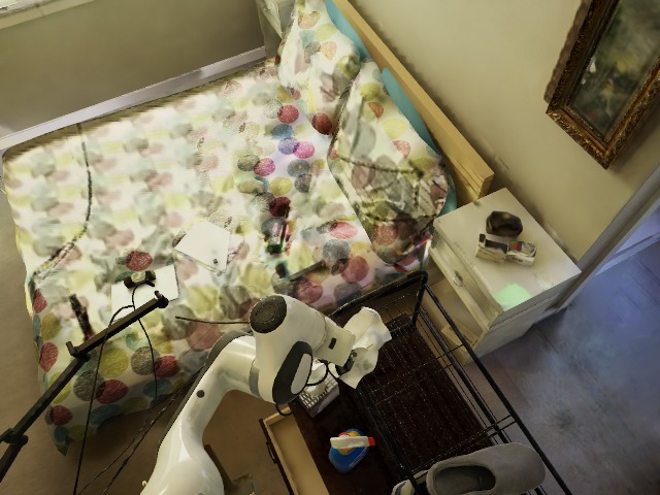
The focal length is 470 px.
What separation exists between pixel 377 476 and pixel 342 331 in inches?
27.61

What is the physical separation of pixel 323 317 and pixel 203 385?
0.793 feet

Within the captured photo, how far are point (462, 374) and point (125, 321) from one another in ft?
3.00

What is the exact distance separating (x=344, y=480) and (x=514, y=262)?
1.00 m

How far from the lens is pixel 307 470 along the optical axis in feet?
4.82

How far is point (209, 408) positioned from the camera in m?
0.79

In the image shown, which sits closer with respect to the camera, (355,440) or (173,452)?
(173,452)

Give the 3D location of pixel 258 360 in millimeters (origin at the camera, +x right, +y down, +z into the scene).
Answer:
(-118, 186, 773)

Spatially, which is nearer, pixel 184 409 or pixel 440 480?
pixel 184 409

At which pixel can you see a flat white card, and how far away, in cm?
(204, 243), 223.3 cm

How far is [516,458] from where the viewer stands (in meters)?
1.00

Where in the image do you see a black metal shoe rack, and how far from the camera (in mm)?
(499, 394), 1129 mm

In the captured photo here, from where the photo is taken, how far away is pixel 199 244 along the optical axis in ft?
7.32

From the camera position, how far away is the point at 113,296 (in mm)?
2094

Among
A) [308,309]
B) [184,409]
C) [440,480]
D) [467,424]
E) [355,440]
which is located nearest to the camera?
[184,409]

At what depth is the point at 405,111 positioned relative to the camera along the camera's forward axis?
221.6 centimetres

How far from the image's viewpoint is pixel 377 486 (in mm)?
1330

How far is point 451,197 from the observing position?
2004 mm

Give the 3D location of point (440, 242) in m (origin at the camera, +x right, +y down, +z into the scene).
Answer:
(0.470, -0.020, 1.988)
